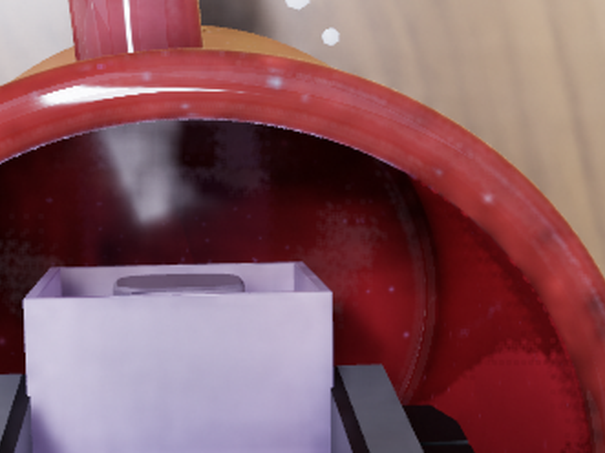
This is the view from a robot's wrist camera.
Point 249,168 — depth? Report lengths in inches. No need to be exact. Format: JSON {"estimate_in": 8}
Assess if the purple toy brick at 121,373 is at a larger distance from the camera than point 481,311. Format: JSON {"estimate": false}
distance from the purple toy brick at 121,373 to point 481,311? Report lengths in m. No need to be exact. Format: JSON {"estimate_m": 0.06}
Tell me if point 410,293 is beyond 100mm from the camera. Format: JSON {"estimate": true}
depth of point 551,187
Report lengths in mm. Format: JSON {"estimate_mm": 210}
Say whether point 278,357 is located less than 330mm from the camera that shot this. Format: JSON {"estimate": true}
